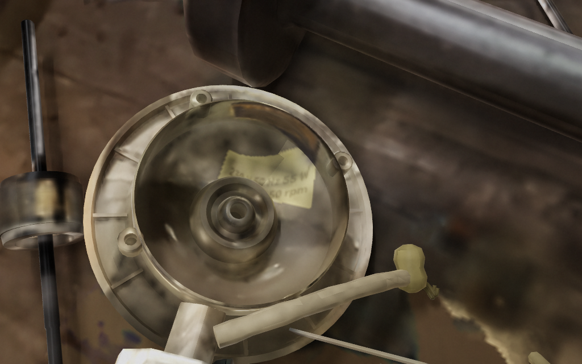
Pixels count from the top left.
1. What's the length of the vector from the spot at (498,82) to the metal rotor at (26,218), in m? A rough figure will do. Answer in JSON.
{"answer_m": 0.20}
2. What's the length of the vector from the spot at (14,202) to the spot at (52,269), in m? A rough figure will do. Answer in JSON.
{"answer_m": 0.03}
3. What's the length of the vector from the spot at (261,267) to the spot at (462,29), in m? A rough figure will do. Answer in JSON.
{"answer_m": 0.12}
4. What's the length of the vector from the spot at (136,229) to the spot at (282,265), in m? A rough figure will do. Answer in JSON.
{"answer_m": 0.07}
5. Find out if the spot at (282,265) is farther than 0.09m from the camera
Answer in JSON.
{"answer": true}
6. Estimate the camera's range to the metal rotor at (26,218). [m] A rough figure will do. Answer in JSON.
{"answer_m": 0.22}
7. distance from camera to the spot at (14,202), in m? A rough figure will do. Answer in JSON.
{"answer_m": 0.22}
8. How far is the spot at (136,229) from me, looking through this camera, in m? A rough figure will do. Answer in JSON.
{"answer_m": 0.18}
